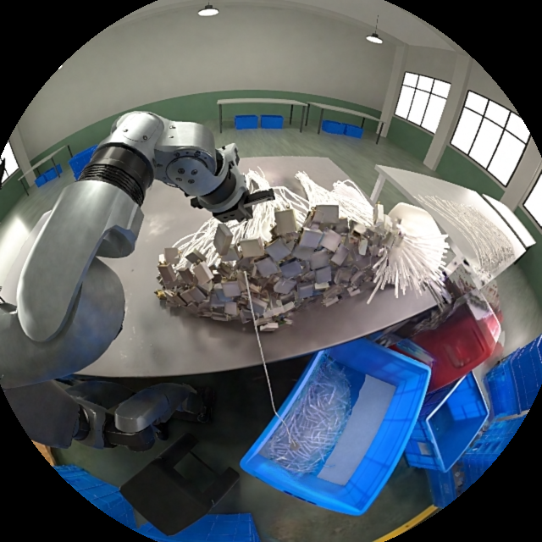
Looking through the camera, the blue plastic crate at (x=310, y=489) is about 33.8 cm away.
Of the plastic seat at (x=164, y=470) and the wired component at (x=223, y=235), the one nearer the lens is the wired component.
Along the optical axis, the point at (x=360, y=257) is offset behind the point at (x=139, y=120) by 25.9 cm.
